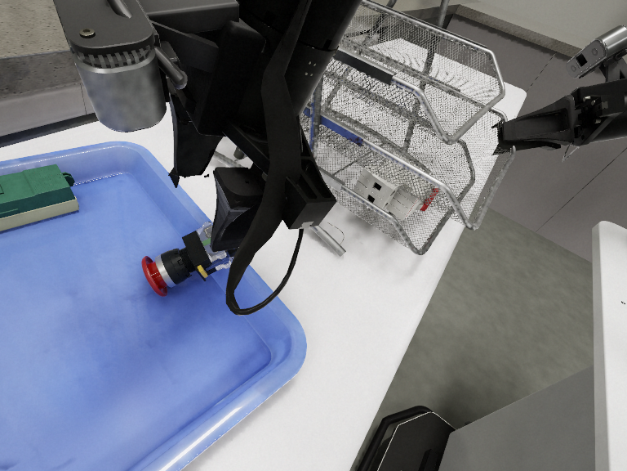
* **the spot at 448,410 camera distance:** 1133 mm
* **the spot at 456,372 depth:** 1245 mm
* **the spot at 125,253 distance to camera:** 293 mm
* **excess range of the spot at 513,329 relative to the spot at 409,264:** 1076 mm
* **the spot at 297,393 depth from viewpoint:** 260 mm
